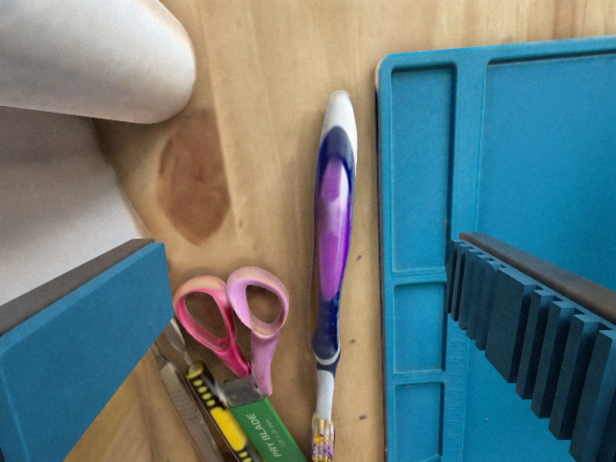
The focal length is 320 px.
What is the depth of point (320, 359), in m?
0.155
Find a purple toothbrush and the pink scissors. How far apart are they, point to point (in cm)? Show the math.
Purple toothbrush: at (327, 269), depth ≈ 13.9 cm
Pink scissors: at (268, 340), depth ≈ 15.4 cm
Difference in the image plane ≈ 4.6 cm
Depth difference = 15.4 - 13.9 = 1.5 cm
Straight-line distance = √(difference in the image plane² + depth difference²) = √(4.6² + 1.5²) = 4.8 cm
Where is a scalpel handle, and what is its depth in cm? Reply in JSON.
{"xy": [191, 424], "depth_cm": 17.3}
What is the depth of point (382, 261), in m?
0.148
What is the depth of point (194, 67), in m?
0.126
